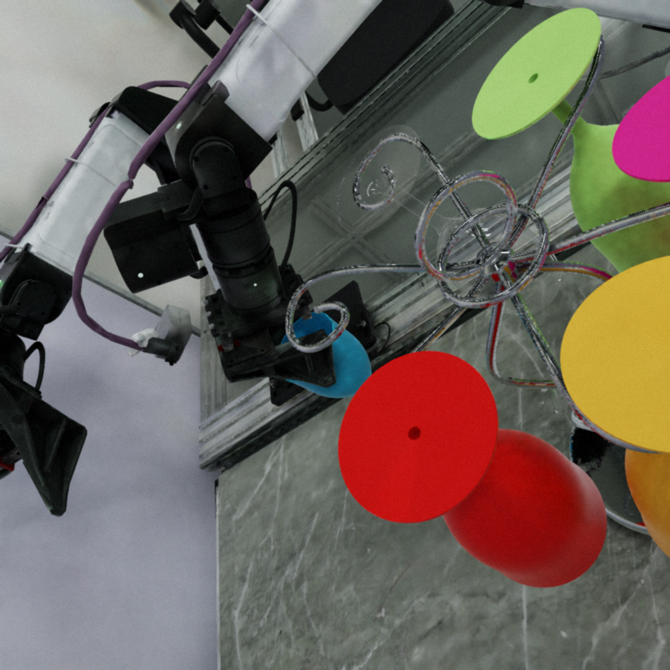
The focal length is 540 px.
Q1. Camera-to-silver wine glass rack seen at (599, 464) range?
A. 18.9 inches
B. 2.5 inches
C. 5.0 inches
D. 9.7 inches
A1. A.

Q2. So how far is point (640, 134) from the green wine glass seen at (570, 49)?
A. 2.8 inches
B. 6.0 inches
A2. A.

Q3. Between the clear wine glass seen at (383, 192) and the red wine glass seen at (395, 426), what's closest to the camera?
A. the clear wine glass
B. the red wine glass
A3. B.

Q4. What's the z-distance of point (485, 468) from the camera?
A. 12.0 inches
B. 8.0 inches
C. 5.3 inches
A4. B.

